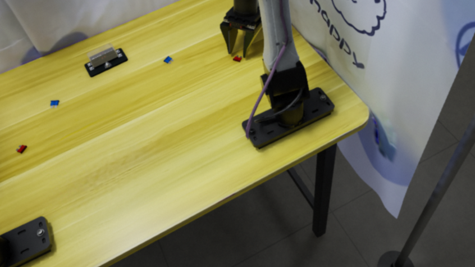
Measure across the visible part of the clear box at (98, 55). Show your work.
Real span: about 6.6 cm
Edges: (89, 60), (114, 48)
Span in the image = sqrt((114 - 89)^2 + (60 - 48)^2) = 28 px
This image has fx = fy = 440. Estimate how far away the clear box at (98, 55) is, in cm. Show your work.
Depth = focal length * real span / span in the image = 440 * 6.6 / 28 = 103.7 cm
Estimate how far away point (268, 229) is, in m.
1.574
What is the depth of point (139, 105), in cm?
102.2
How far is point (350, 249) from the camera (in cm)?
150.9
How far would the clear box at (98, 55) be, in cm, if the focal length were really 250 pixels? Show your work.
Depth = focal length * real span / span in the image = 250 * 6.6 / 28 = 58.9 cm
